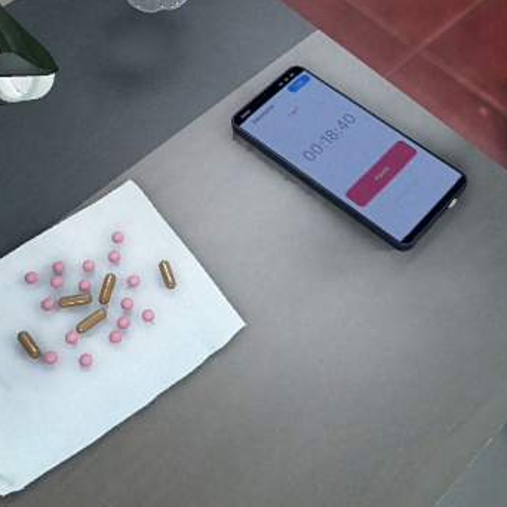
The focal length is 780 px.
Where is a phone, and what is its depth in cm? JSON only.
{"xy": [322, 114], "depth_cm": 57.4}
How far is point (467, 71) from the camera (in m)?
1.60
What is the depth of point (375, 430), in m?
0.46
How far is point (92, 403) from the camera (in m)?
0.47
